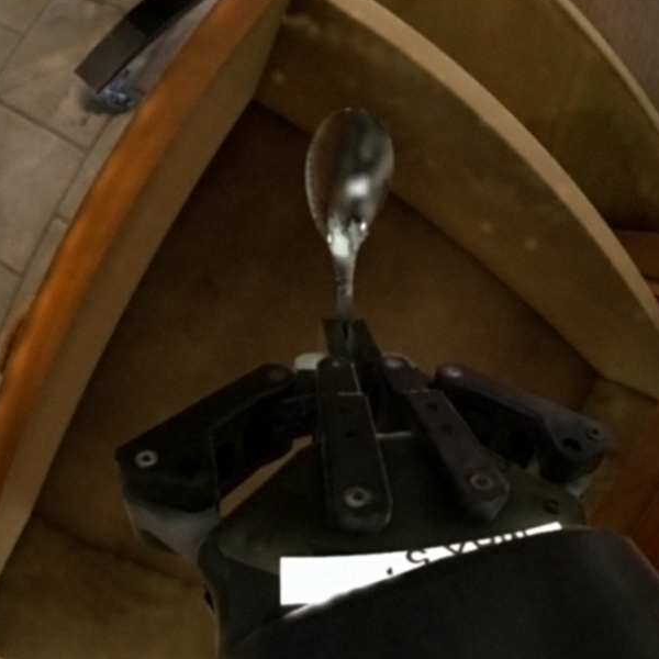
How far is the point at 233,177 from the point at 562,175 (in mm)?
165

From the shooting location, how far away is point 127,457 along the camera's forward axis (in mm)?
79

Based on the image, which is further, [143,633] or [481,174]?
[143,633]

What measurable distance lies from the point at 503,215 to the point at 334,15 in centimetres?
11.9

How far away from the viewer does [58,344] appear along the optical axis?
0.085 m

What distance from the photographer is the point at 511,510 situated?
0.247ft

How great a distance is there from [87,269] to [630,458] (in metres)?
0.241

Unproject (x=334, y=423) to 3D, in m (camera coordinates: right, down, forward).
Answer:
(0.001, 0.021, 0.092)

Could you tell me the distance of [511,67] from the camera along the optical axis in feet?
0.609

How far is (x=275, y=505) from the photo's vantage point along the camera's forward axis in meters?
0.075

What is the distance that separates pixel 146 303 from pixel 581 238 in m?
0.220

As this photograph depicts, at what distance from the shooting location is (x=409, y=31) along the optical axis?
10.2cm

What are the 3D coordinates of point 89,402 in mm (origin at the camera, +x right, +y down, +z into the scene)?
(-143, 48, 219)

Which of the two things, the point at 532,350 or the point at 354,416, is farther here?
the point at 532,350

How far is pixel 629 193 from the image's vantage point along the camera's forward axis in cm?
21.9

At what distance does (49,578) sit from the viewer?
0.624ft

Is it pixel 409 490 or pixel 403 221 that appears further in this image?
pixel 403 221

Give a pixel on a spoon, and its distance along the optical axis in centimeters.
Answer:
(343, 200), 15.4 centimeters
